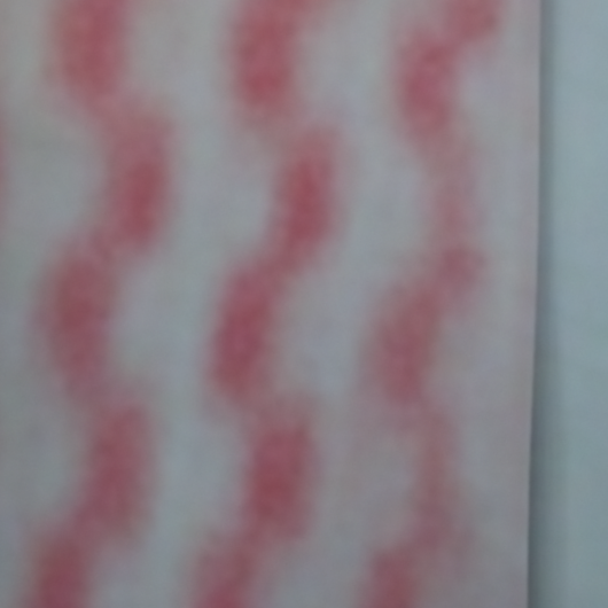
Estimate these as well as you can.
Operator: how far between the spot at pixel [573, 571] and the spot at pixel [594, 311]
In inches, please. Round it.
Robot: Roughly 1 inch
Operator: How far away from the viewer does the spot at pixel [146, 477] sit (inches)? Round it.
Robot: Roughly 6 inches
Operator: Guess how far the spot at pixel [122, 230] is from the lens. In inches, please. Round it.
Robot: Roughly 6 inches
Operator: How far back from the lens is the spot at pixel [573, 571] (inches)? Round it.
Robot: Roughly 6 inches
